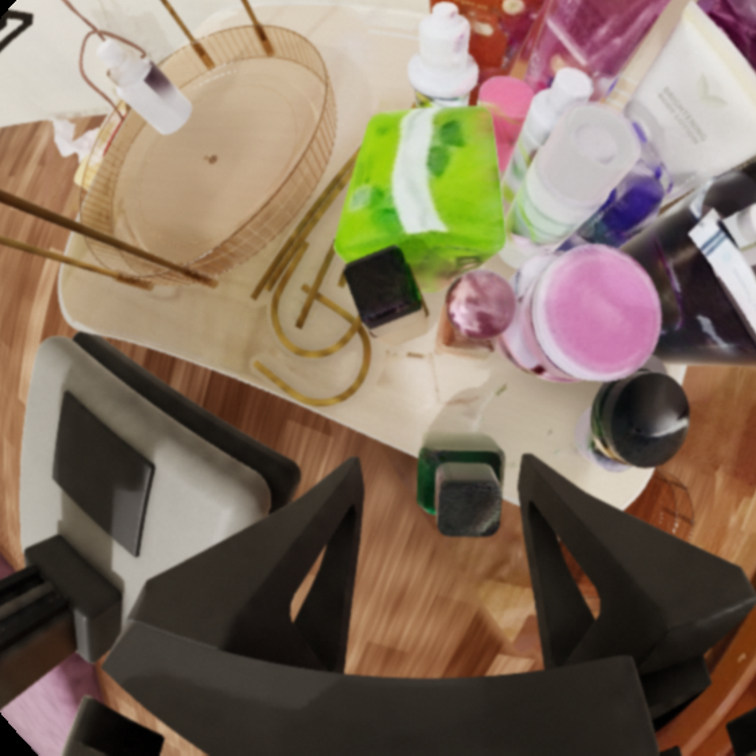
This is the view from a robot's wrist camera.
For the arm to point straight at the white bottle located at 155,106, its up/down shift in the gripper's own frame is 18.5 centimeters up.
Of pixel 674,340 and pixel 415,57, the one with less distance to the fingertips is pixel 674,340.
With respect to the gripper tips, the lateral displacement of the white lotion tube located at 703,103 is 12.6 centimeters right.
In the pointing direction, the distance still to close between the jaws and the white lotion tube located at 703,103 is 7.1 centimeters.
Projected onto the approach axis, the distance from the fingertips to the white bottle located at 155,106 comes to 19.2 centimeters.
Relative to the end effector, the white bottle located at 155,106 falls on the left.
